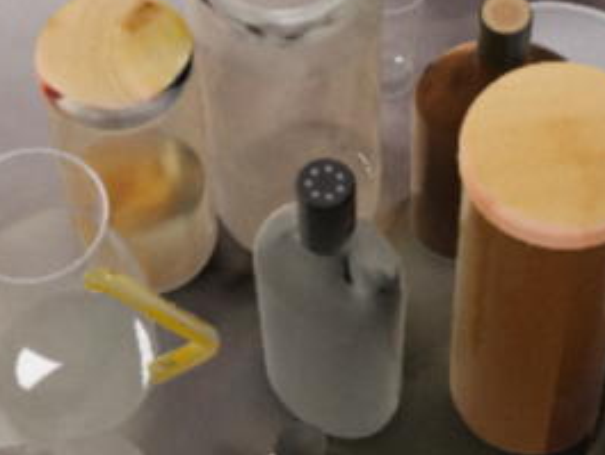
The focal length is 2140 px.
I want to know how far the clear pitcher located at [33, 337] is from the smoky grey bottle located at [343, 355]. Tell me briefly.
approx 17.0 centimeters
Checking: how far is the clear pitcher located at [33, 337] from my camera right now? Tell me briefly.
117.2 centimeters.
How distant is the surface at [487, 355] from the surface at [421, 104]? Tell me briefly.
14.5 centimeters
